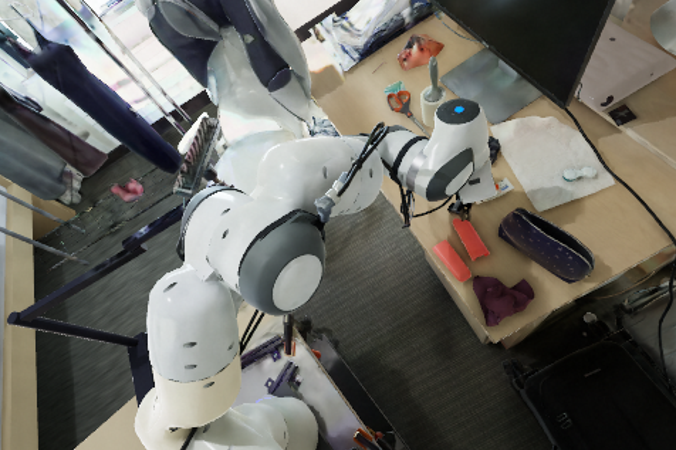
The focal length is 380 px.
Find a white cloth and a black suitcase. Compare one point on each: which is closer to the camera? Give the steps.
White cloth: pixel (544, 162), depth ≈ 97.4 cm
Black suitcase: pixel (600, 446), depth ≈ 109.8 cm
Comparison: 97.4 < 109.8
Closer: white cloth
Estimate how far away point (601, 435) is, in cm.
110.5
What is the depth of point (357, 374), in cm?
162.2
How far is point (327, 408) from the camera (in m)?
0.878
